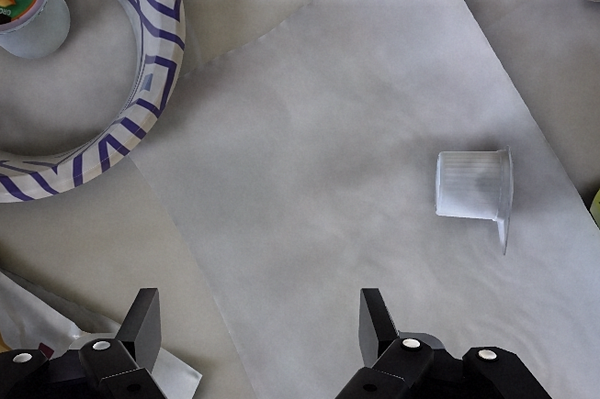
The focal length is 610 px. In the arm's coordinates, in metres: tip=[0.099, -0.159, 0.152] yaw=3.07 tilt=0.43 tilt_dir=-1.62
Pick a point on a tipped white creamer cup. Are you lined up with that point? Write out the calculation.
Tipped white creamer cup: pixel (491, 179)
Going straight down, the gripper lands at: (266, 301)
Offset right in the image ≈ 0.096 m
Offset up in the image ≈ 0.052 m
Image right, in the arm's axes = (cos(yaw), sin(yaw)) = (cos(3.07), sin(3.07)) = (-0.997, 0.072)
Image up, in the arm's axes = (-sin(yaw), cos(yaw)) = (-0.072, -0.997)
Move = offset right × image right + offset up × image up = 0.096 × (-0.997, 0.072) + 0.052 × (-0.072, -0.997) = (-0.099, -0.045) m
New position = tip + move = (0.099, -0.159) + (-0.099, -0.045) = (0.000, -0.204) m
Length of the move = √((-0.099)² + (-0.045)²) = 0.109 m
Lined up (within 0.02 m)? 0.109 ≥ 0.02, so no
